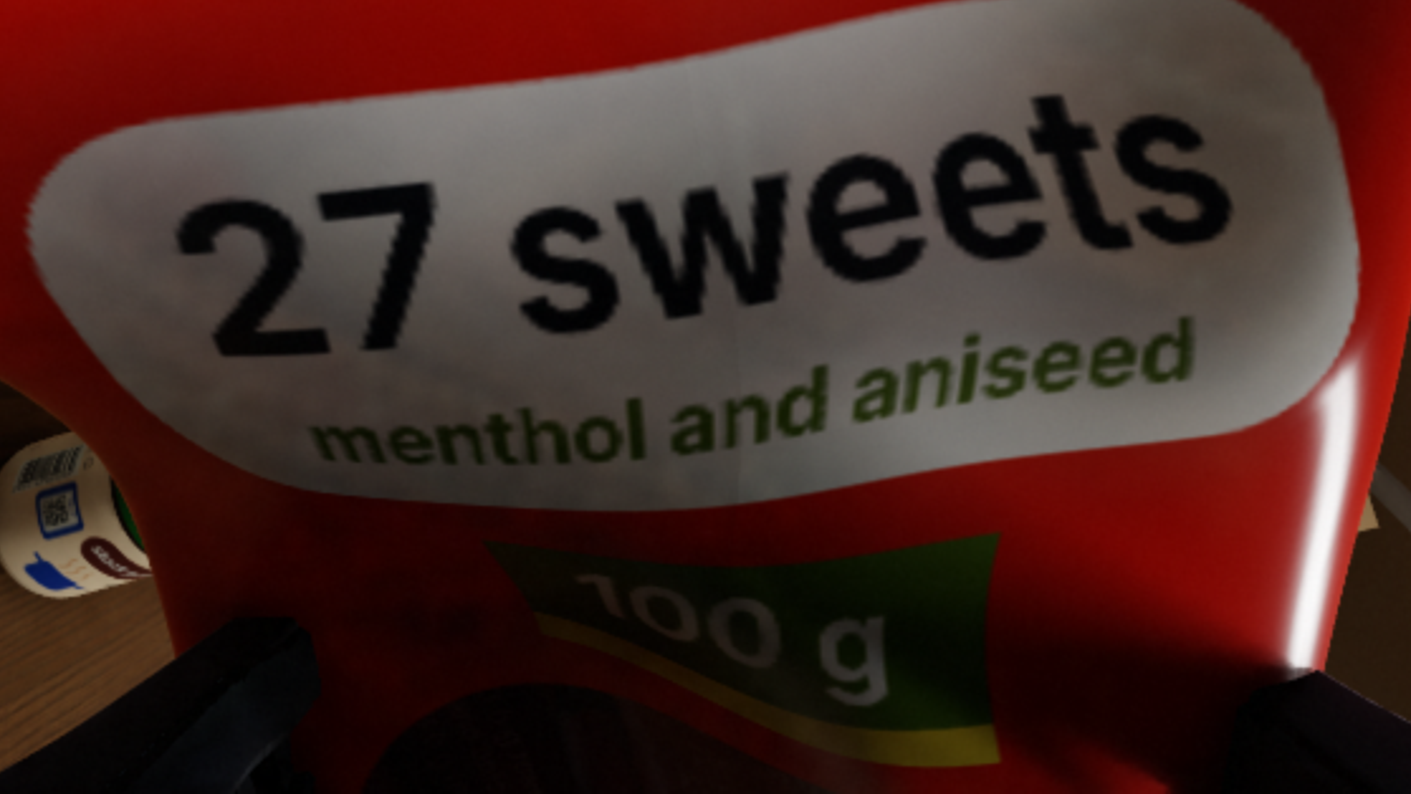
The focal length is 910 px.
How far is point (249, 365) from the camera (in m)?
0.057
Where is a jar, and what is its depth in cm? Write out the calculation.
Location: (67, 527)
Endpoints: (23, 447), (87, 591)
Apparent span = √((87 - 23)² + (591 - 447)²) = 158 px
True span ≈ 6.3 cm
Depth = focal length · true span / apparent span = 910 · 6.3 / 158 = 36.3 cm
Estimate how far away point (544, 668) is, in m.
0.077
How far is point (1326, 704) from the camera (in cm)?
6.0
